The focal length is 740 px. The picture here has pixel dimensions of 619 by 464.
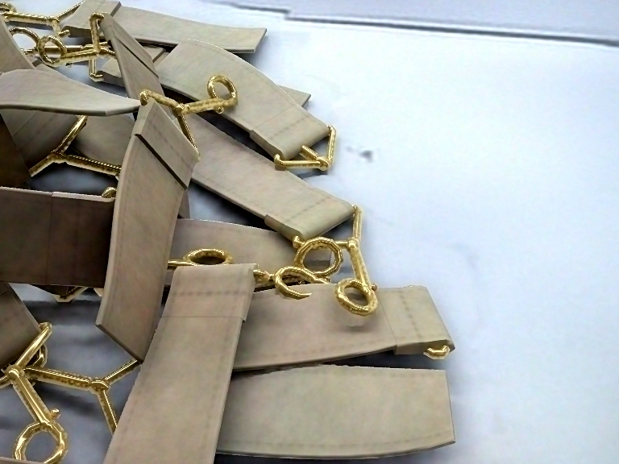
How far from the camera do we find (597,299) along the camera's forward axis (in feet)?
0.970

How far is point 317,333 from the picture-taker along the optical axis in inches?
10.44

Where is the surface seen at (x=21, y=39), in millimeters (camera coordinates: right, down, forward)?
(-162, -109, 416)

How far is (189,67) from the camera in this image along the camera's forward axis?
1.227 ft

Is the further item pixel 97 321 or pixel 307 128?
pixel 307 128

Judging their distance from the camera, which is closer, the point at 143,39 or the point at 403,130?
the point at 403,130

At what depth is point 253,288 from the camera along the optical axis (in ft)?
0.861

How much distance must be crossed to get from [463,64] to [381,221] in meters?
0.130

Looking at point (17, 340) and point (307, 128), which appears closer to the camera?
point (17, 340)

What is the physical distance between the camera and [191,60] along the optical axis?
1.239 feet

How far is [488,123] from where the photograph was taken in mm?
371

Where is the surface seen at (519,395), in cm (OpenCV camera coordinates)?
(7.5, 5.9, 26.5)

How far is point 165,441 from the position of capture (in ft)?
0.767

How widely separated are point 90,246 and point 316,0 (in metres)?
0.248

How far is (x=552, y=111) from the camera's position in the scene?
378 mm

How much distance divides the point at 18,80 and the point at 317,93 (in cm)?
14.6

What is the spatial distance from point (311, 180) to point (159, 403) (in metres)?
0.136

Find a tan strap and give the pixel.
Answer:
[139, 226]
